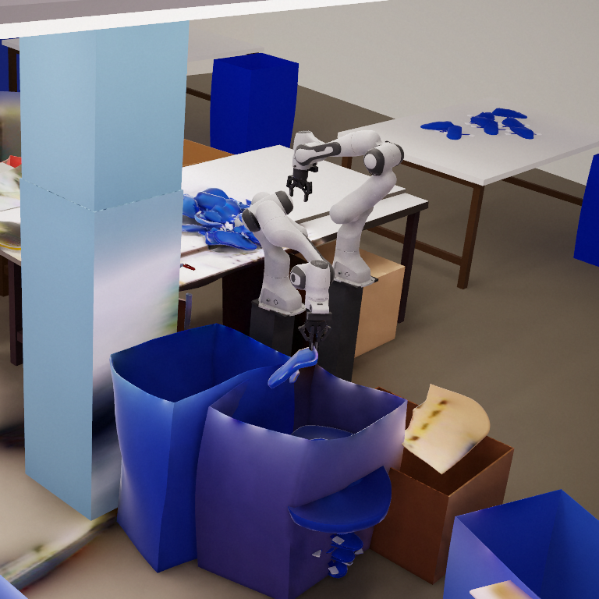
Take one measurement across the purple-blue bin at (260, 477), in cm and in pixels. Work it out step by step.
True span ≈ 91.2 cm
Edge pixels: (245, 586), (330, 373)
Span in pixels = √((330 − 245)² + (586 − 373)²) = 229 px
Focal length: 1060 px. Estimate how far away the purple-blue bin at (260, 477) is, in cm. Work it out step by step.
Depth = focal length × true span / span in pixels = 1060 × 91.2 / 229 = 422.1 cm
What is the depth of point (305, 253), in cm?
414.7
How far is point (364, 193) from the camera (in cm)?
482.4
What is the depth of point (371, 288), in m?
5.93
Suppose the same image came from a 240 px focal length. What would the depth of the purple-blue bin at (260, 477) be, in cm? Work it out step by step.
Depth = focal length × true span / span in pixels = 240 × 91.2 / 229 = 95.6 cm
